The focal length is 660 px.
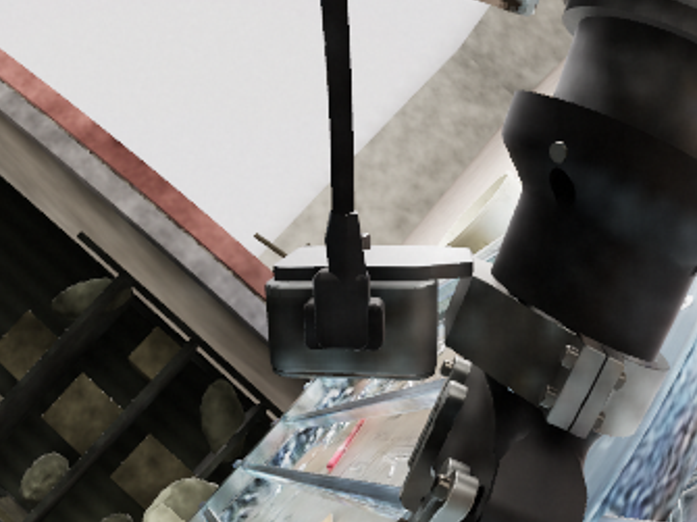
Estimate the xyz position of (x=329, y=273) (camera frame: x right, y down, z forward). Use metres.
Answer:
(-0.004, 0.003, 0.143)

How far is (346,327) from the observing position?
0.469 feet

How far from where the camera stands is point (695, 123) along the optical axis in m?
0.129

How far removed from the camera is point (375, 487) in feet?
1.651

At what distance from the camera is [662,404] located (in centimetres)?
26.1

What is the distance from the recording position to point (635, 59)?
5.32 inches

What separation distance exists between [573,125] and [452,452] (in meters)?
0.098

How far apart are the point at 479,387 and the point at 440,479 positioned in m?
0.052

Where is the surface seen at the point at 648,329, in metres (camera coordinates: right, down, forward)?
(0.070, 0.013, 0.143)

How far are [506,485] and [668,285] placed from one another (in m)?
0.058

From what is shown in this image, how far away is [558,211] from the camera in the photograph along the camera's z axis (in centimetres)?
14.6

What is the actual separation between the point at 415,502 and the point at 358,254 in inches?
3.87

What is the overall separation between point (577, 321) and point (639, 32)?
6.6 centimetres

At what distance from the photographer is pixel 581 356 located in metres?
0.134

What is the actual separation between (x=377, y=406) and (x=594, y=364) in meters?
0.652

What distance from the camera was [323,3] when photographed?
12.9 cm

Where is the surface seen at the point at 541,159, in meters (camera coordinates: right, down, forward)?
(0.043, -0.023, 0.142)

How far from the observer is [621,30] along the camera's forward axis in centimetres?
13.8
